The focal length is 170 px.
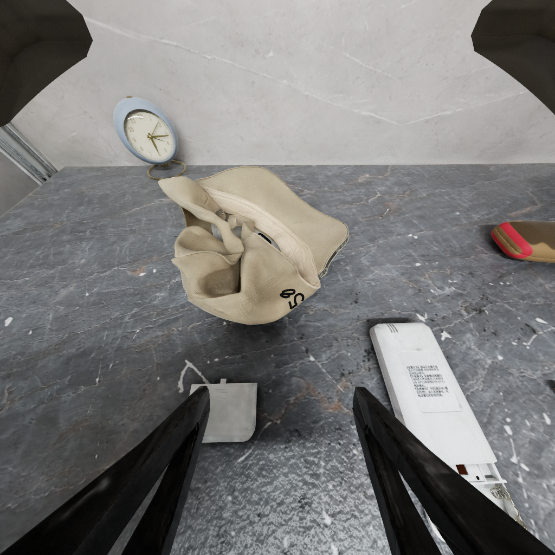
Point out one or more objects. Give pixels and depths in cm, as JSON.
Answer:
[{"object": "brown striped pouch", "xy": [509, 240], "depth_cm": 21.6}, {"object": "beige cap", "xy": [220, 228], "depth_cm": 17.6}, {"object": "light blue round clock", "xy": [151, 144], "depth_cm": 28.2}]

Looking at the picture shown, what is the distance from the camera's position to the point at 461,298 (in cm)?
19.5

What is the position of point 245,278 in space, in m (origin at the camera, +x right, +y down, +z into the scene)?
(-0.029, 0.001, 0.151)

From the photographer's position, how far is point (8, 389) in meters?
0.147

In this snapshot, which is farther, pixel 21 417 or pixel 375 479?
pixel 21 417

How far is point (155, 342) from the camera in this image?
16.8cm

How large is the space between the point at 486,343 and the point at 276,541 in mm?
239

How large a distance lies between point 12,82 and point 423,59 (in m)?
0.491

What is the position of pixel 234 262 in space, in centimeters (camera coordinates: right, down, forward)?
(-4.1, -1.5, 16.4)

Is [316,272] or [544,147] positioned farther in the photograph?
[544,147]

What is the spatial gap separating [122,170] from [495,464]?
631mm

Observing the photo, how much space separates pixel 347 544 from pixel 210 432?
0.107 meters

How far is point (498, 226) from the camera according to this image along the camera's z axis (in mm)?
229

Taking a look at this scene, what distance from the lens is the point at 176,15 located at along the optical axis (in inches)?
9.12

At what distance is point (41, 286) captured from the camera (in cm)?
20.1

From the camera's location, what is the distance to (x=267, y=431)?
0.132 meters

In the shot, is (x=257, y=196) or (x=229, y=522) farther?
(x=257, y=196)

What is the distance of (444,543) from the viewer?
0.344ft
